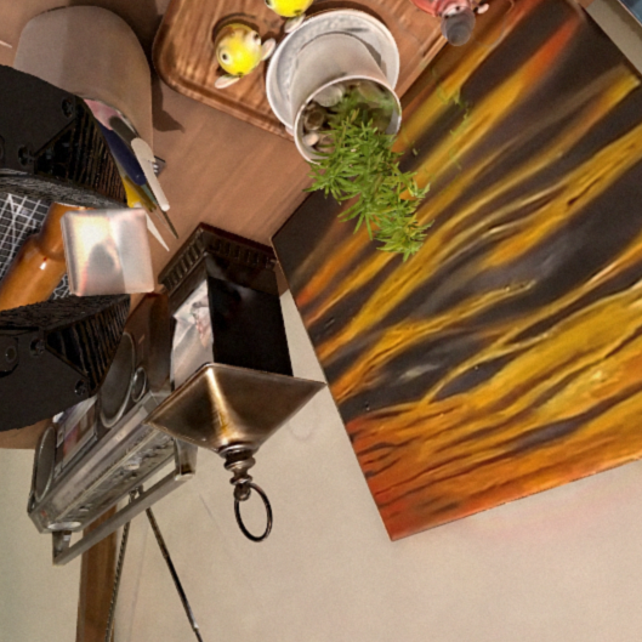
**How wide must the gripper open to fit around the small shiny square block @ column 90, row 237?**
3.0cm.

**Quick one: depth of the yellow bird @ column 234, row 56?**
31.6cm.

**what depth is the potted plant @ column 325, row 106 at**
32.1cm.

